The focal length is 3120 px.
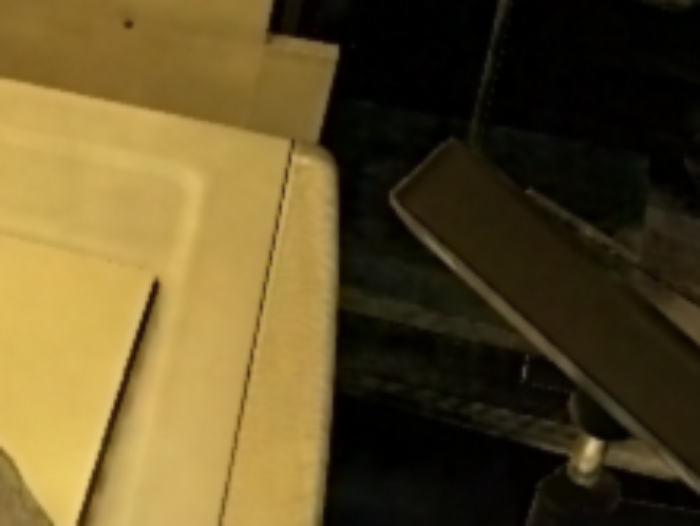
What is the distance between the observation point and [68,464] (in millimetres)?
1432

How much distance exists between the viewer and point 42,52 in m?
1.76

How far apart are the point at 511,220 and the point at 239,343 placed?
47.5cm

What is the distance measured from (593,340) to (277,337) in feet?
1.67

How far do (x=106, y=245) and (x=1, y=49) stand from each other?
0.24m

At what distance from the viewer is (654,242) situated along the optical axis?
229.9 centimetres

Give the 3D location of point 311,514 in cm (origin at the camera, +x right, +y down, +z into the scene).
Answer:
(-1.8, 11.7, 144.6)

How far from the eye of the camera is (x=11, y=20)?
1.74 meters

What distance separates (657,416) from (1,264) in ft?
1.89

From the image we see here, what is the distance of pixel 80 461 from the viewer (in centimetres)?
143.5

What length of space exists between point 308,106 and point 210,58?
0.06 meters

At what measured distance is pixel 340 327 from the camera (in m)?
2.24

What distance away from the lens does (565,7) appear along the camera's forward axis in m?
2.06

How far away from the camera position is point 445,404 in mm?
2270

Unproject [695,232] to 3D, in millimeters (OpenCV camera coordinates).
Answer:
(254, -22, 2312)

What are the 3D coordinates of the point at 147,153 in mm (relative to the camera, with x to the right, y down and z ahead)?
(-104, -56, 1605)

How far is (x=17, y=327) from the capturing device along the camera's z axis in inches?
58.63
